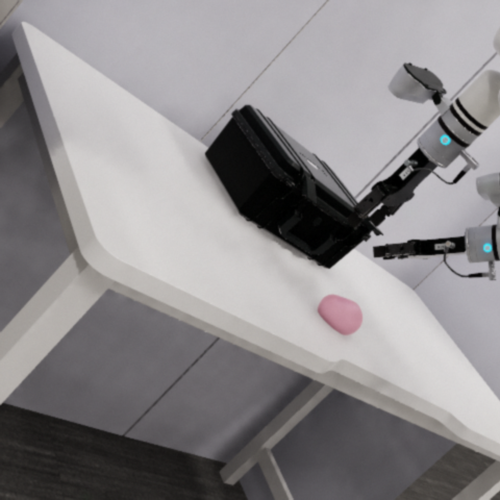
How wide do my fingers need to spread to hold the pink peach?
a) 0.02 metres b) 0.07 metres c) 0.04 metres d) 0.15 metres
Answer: b) 0.07 metres
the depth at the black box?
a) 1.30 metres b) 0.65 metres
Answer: a) 1.30 metres
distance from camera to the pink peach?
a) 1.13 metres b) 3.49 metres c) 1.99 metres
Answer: a) 1.13 metres
